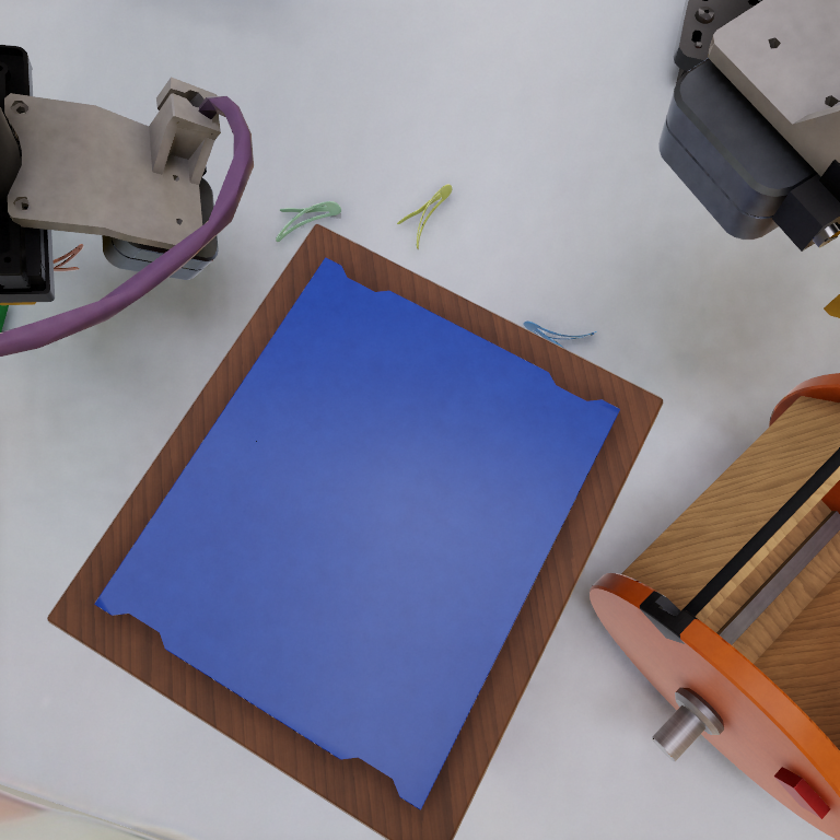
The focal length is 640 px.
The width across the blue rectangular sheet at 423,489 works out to 0.11 m.
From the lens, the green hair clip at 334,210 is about 0.40 m away.
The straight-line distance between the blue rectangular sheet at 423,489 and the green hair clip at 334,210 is 0.26 m.
